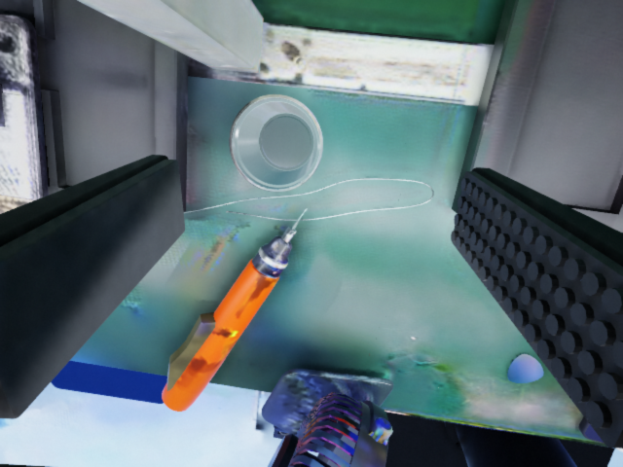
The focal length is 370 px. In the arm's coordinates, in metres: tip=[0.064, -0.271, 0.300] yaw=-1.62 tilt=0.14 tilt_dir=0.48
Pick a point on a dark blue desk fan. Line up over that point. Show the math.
Dark blue desk fan: at (335, 406)
Spot straight below the gripper: (338, 149)
Gap right in the picture ≈ 0.011 m
Gap up in the picture ≈ -0.180 m
Picture right, in the arm's axes = (cos(yaw), sin(yaw)) = (cos(-1.62), sin(-1.62)) = (-0.049, -0.999)
Picture up, in the arm's axes = (-sin(yaw), cos(yaw)) = (0.999, -0.049)
Move = gap right * picture right + gap up * picture up = 0.011 * (-0.049, -0.999) + (-0.180) * (0.999, -0.049) = (-0.180, -0.002) m
New position = tip + move = (0.064, -0.271) + (-0.180, -0.002) = (-0.116, -0.273) m
Distance to move = sqrt((-0.180)^2 + (-0.002)^2) = 0.180 m
Lined up before the move (within 0.02 m)? 0.180 >= 0.02, so no
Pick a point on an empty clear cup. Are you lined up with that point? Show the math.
Empty clear cup: at (267, 136)
Spot straight below the gripper: (338, 149)
Gap right in the picture ≈ -0.058 m
Gap up in the picture ≈ 0.008 m
Picture right, in the arm's axes = (cos(yaw), sin(yaw)) = (cos(-1.62), sin(-1.62)) = (-0.049, -0.999)
Picture up, in the arm's axes = (-sin(yaw), cos(yaw)) = (0.999, -0.049)
Move = gap right * picture right + gap up * picture up = -0.058 * (-0.049, -0.999) + 0.008 * (0.999, -0.049) = (0.011, 0.058) m
New position = tip + move = (0.064, -0.271) + (0.011, 0.058) = (0.075, -0.213) m
Distance to move = sqrt(0.011^2 + 0.058^2) = 0.059 m
Lined up (within 0.02 m)? 0.059 >= 0.02, so no
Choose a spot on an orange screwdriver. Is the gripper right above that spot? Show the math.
Orange screwdriver: at (195, 377)
Spot straight below the gripper: (338, 149)
Gap right in the picture ≈ -0.117 m
Gap up in the picture ≈ -0.206 m
Picture right, in the arm's axes = (cos(yaw), sin(yaw)) = (cos(-1.62), sin(-1.62)) = (-0.049, -0.999)
Picture up, in the arm's axes = (-sin(yaw), cos(yaw)) = (0.999, -0.049)
Move = gap right * picture right + gap up * picture up = -0.117 * (-0.049, -0.999) + (-0.206) * (0.999, -0.049) = (-0.200, 0.127) m
New position = tip + move = (0.064, -0.271) + (-0.200, 0.127) = (-0.136, -0.144) m
Distance to move = sqrt((-0.200)^2 + 0.127^2) = 0.237 m
Lined up (within 0.02 m)? 0.237 >= 0.02, so no
